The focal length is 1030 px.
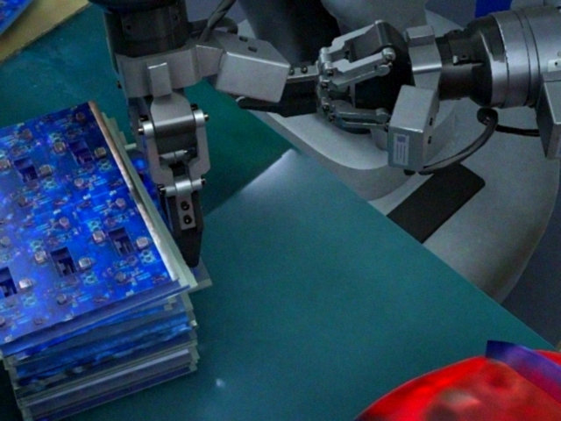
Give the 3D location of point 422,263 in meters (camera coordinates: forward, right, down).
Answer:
(0.820, 0.113, 0.042)

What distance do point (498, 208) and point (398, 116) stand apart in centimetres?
63.6

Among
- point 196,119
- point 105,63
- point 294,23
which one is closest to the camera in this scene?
point 196,119

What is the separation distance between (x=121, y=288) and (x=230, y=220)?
7.93 inches

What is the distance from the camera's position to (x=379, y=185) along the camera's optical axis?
1.299m

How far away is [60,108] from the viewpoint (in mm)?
905

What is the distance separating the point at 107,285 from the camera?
0.652 meters

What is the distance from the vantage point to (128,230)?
67.7 centimetres

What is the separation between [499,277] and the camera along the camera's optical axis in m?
1.339

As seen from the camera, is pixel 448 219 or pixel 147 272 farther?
pixel 448 219

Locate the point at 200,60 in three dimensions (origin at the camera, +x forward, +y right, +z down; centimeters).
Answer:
(60.8, -4.7, -8.8)

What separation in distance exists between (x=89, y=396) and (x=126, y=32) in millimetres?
271

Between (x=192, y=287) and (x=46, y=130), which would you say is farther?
(x=46, y=130)

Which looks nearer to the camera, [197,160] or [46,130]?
[197,160]

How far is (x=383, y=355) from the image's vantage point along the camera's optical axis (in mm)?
770

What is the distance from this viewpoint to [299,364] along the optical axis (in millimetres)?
764

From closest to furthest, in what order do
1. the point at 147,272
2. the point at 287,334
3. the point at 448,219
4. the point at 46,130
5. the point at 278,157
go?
the point at 147,272
the point at 46,130
the point at 287,334
the point at 278,157
the point at 448,219

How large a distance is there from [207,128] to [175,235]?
25.8 cm

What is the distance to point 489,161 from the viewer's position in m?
1.376

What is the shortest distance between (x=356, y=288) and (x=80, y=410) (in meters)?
0.229

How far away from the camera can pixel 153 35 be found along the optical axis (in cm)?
58.7

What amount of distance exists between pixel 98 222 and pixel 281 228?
19.8 cm

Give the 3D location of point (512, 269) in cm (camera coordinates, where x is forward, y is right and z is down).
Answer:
(136.2, 30.7, 7.8)
